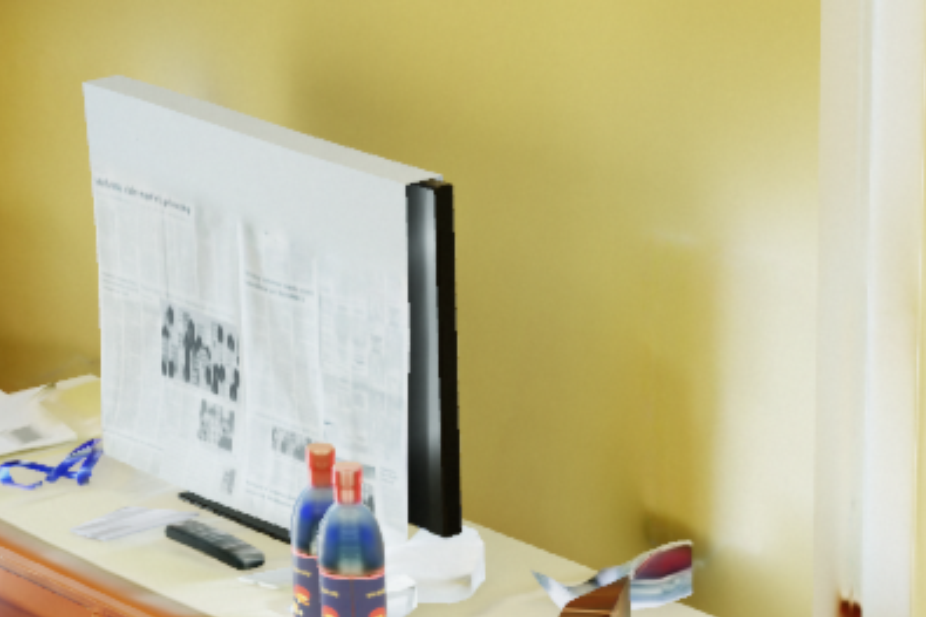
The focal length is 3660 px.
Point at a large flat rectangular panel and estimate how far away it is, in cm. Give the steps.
Location: (226, 202)
Edges: (225, 506), (263, 119)
Size in pixels = √((263 - 225)² + (506 - 119)²) = 389 px
Physical size ≈ 51.9 cm
Distance from the camera = focal length × physical size / size in pixels = 3660 × 51.9 / 389 = 488.3 cm
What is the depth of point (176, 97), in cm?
480.5
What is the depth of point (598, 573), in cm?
454.7
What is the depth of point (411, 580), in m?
4.489
